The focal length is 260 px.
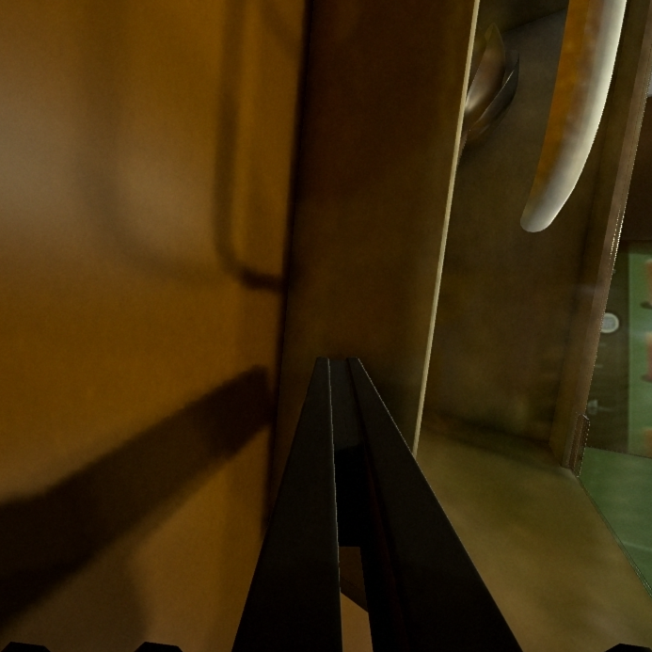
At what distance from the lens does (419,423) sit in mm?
80

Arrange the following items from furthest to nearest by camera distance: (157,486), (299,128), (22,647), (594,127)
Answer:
(299,128)
(157,486)
(594,127)
(22,647)

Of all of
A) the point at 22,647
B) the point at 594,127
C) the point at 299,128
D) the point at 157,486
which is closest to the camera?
the point at 22,647

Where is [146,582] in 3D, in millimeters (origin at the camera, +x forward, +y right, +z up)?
(69, -49, -70)

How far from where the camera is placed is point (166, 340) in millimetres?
67

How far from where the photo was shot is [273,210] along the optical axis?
3.66 inches

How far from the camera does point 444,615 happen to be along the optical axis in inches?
0.82

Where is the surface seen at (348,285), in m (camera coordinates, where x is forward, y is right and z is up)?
(0.089, 0.008, 0.014)

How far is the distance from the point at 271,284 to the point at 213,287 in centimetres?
2.4

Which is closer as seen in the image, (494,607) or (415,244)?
(494,607)

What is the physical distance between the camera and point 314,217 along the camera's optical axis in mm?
97

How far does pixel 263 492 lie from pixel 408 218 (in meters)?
0.117

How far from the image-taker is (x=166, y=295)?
6.6 centimetres

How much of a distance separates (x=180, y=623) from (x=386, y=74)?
0.184 m

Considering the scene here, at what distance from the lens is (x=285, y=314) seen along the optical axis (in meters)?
0.105

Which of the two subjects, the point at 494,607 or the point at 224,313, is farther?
the point at 224,313

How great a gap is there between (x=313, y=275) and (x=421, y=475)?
75 mm

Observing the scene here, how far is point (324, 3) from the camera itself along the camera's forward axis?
9.4cm

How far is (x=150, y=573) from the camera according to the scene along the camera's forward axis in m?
0.070

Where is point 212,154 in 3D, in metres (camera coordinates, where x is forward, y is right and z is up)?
(0.072, -0.031, 0.047)

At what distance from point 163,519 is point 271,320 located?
6.8 cm

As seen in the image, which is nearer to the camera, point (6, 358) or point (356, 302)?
point (6, 358)
